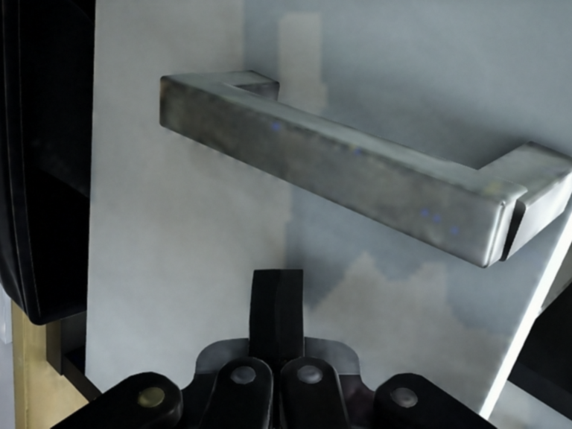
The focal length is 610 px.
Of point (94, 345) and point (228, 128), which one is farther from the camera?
point (94, 345)

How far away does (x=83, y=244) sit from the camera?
0.375m

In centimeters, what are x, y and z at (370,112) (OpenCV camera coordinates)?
(2.0, -2.4, 14.5)

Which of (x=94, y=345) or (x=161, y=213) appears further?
(x=94, y=345)

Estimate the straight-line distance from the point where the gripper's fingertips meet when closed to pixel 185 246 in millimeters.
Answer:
50

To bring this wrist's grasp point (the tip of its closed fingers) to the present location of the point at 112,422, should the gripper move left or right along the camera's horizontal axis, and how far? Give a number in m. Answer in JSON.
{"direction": "left", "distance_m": 0.031}

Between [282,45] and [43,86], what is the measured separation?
311 millimetres

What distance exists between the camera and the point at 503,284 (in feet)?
0.437

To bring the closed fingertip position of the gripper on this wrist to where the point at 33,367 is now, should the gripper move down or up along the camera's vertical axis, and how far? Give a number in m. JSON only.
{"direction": "down", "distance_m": 0.178}

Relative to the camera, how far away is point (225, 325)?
204 mm

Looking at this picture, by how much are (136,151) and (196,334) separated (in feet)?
0.221

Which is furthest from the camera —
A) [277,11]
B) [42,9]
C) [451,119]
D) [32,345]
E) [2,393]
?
[2,393]

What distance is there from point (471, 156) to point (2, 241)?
0.815ft

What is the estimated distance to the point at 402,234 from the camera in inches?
5.80

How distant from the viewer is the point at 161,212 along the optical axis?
21.1 centimetres

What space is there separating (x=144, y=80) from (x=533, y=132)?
0.412 feet

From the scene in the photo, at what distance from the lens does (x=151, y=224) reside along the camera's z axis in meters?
0.217

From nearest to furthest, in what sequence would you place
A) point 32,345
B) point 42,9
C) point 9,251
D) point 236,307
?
point 236,307 < point 9,251 < point 42,9 < point 32,345

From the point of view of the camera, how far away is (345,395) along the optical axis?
0.128 metres

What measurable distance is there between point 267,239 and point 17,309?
68.2 cm

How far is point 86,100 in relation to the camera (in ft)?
1.429

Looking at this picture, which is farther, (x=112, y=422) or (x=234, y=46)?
(x=234, y=46)

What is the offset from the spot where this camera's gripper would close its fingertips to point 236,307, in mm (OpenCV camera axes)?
(-14, 6, 27)

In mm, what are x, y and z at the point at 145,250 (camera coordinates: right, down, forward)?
(-51, 13, 224)

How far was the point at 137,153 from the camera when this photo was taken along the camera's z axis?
8.33 inches

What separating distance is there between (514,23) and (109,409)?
4.23 inches

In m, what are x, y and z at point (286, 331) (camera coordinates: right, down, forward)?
(0.000, 0.027, 0.141)
